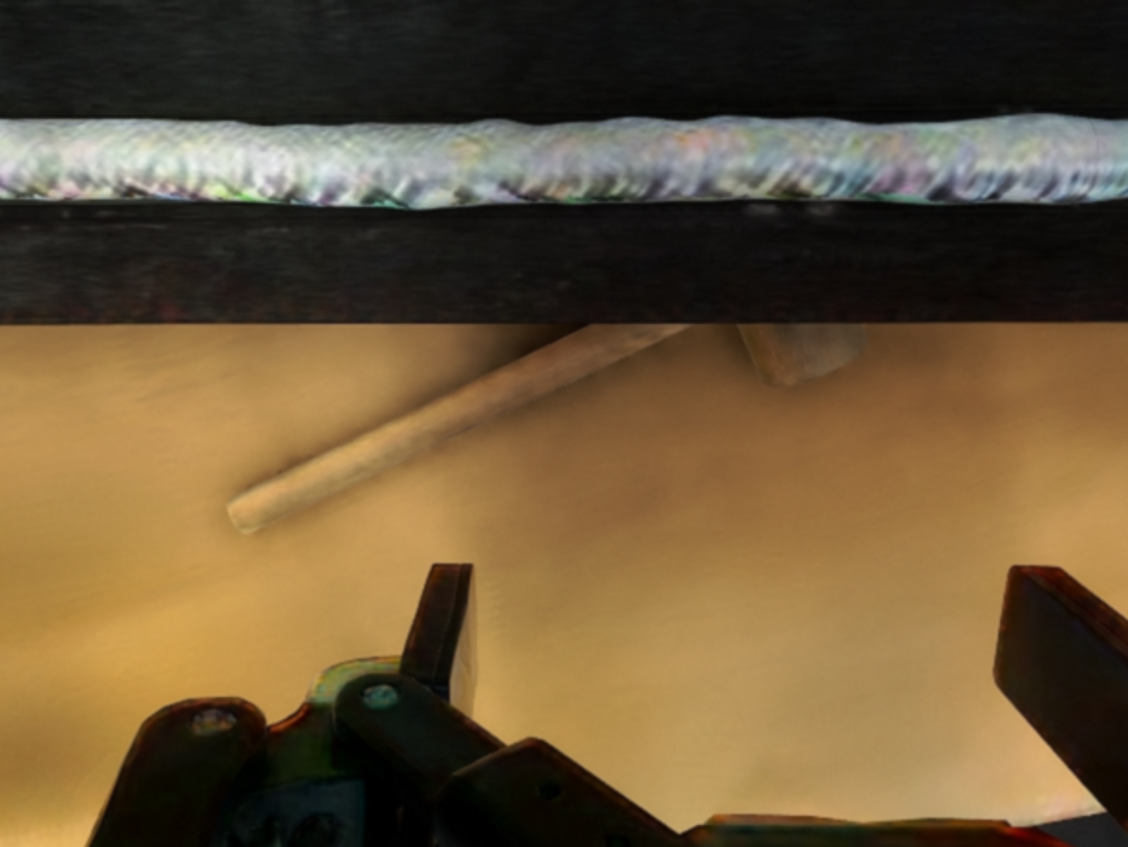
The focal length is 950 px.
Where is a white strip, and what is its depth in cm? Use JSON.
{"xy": [560, 172], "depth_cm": 18.8}
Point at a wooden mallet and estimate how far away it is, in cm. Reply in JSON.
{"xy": [357, 460], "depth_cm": 26.1}
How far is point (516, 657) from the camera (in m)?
0.29
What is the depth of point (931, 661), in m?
0.28
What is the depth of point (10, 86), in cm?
19.8
